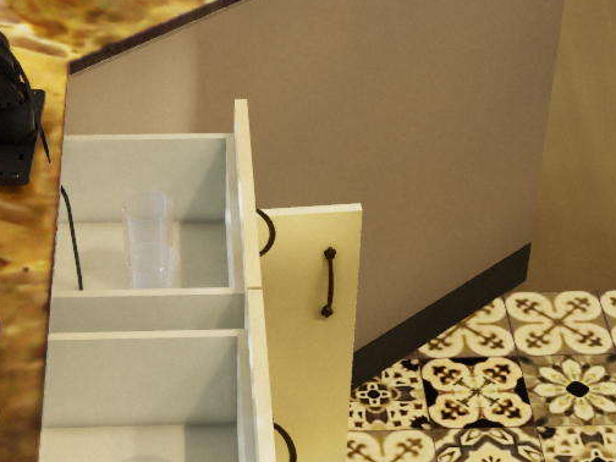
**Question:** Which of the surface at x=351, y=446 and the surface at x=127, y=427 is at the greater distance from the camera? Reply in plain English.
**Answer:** Of the surface at x=351, y=446 and the surface at x=127, y=427, the camera is farther from the surface at x=351, y=446.

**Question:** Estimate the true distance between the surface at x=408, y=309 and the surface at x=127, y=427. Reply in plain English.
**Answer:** Going straight from the surface at x=408, y=309 to the surface at x=127, y=427 covers 1.3m.

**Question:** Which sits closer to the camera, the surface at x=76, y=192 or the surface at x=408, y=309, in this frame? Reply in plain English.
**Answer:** In the depth comparison of the surface at x=76, y=192 and the surface at x=408, y=309, the closer one is the surface at x=76, y=192.

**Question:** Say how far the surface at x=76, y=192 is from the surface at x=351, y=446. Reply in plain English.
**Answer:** Going straight from the surface at x=76, y=192 to the surface at x=351, y=446 covers 1.0m.

